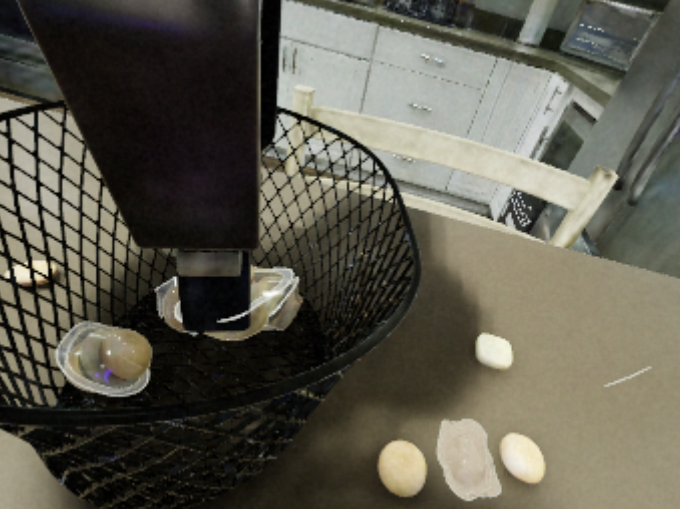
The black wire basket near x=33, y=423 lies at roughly 6.7 centimetres from the camera.
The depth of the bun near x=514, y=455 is 18.0 centimetres.
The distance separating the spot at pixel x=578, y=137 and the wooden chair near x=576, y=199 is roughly 113.9 centimetres.
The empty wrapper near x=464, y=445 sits 17.9 centimetres from the camera.
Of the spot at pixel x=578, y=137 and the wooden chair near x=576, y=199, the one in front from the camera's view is the wooden chair near x=576, y=199.
